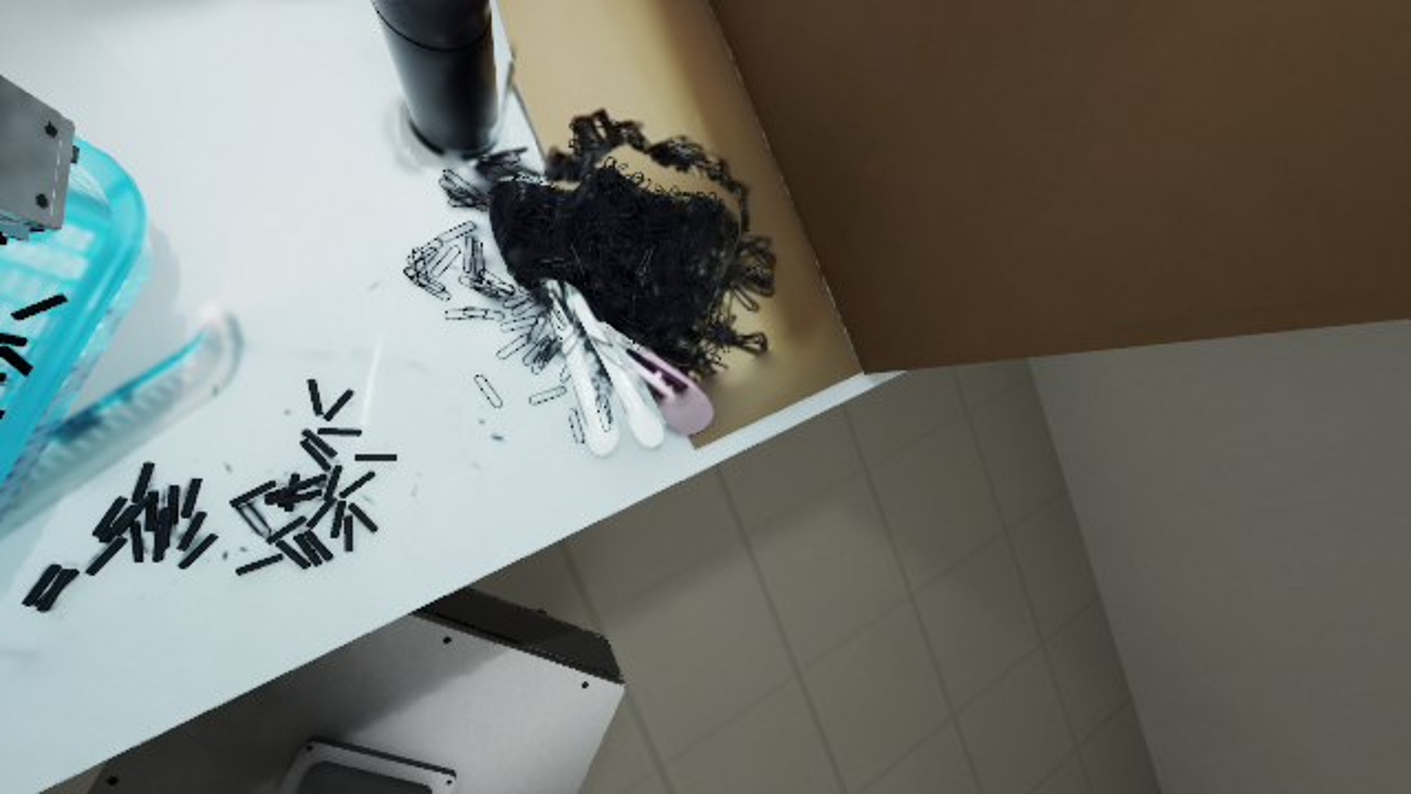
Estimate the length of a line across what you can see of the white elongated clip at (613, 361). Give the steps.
Physical size ≈ 13.9 cm
Endpoints: (578, 291), (655, 445)
Size in pixels = √((655 - 578)² + (445 - 291)²) = 172 px
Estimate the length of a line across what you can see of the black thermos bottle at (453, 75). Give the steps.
Physical size ≈ 5.9 cm
Endpoints: (399, 80), (495, 72)
Size in pixels = √((495 - 399)² + (80 - 72)²) = 96 px
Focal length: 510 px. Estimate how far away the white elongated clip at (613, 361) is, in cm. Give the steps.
Distance from the camera = focal length × physical size / size in pixels = 510 × 13.9 / 172 = 41.2 cm
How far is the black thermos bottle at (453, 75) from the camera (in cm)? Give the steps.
Distance from the camera = focal length × physical size / size in pixels = 510 × 5.9 / 96 = 31.3 cm
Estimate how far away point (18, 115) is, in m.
0.18
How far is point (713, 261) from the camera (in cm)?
42.4
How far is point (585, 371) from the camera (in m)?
0.41
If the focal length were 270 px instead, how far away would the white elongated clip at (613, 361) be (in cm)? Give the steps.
Distance from the camera = focal length × physical size / size in pixels = 270 × 13.9 / 172 = 21.8 cm
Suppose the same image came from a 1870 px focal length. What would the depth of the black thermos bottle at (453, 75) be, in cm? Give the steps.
Distance from the camera = focal length × physical size / size in pixels = 1870 × 5.9 / 96 = 114.9 cm
